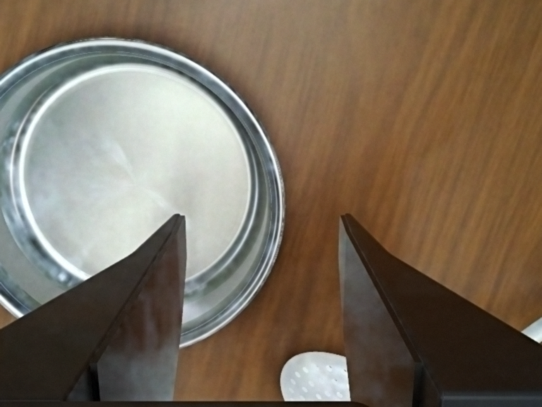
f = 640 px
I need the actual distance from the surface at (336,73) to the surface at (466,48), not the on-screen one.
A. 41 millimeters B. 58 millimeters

A

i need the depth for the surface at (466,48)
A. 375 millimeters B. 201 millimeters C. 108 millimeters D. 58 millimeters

B

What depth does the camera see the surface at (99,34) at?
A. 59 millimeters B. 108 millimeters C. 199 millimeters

C

